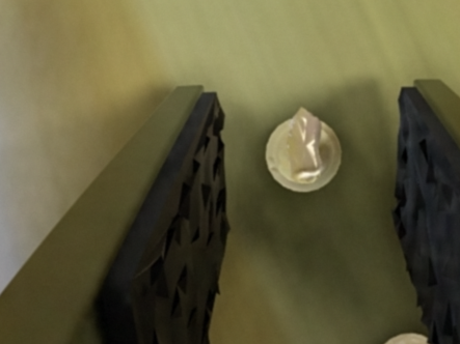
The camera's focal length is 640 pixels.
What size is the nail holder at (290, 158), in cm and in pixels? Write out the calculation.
True span: about 1.2 cm
Edge pixels: (277, 180), (330, 127)
Span in pixels = sqrt((330 - 277)^2 + (180 - 127)^2) = 75 px
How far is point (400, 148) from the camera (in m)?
0.088
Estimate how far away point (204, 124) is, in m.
0.075
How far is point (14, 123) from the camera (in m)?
0.102
